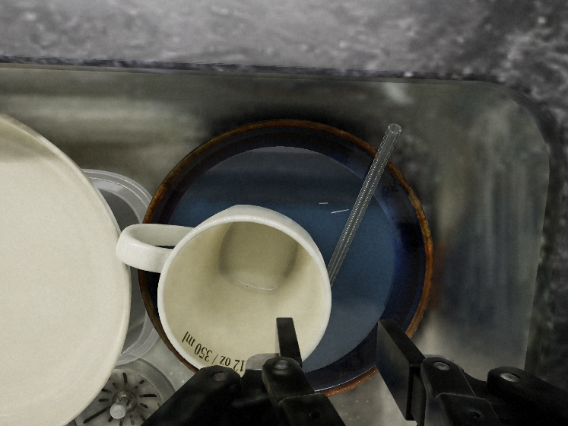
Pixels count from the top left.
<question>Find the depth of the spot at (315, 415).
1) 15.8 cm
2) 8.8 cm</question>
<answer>2</answer>
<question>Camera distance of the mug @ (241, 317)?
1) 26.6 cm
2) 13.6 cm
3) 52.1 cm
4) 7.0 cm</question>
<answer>1</answer>
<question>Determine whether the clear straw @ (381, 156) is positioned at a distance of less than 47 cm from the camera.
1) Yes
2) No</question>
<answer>1</answer>
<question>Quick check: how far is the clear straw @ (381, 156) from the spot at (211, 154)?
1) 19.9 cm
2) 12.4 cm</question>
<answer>2</answer>
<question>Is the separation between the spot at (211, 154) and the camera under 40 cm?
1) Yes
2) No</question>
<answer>1</answer>
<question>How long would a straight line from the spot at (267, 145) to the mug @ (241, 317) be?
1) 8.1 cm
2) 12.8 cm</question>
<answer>2</answer>
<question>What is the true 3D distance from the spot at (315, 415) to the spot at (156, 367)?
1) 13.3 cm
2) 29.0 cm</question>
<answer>2</answer>
